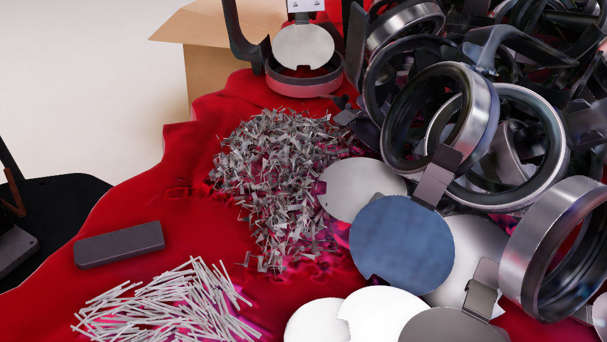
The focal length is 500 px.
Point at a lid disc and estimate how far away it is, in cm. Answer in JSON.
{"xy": [302, 35], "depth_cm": 45.9}
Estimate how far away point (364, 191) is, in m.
0.317
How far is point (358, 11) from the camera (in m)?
0.326
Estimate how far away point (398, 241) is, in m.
0.274
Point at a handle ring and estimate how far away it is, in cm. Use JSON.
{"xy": [477, 107], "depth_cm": 25.9}
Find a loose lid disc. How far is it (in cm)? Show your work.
Position in the image: (395, 230)
Opposite edges: (356, 214), (445, 221)
Size in pixels = √((445 − 356)² + (221 − 214)²) = 89 px
True size ≈ 4.7 cm
Depth = focal length × true size ÷ size in pixels = 500 × 4.7 ÷ 89 = 26.4 cm
